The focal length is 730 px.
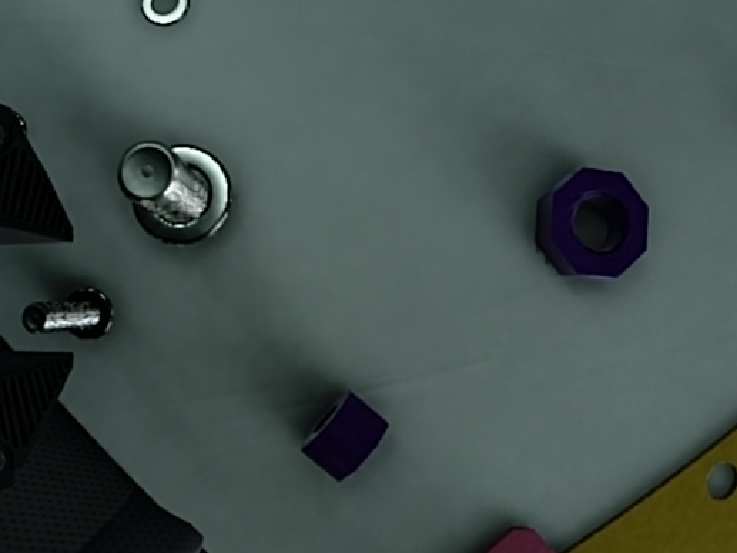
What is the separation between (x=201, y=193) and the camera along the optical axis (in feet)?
0.798

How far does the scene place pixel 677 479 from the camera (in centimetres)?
27.4

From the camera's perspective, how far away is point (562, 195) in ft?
0.845

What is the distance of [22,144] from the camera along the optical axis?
0.531 ft

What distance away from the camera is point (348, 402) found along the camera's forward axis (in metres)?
0.248

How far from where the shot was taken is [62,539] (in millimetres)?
218

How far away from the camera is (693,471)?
0.902ft
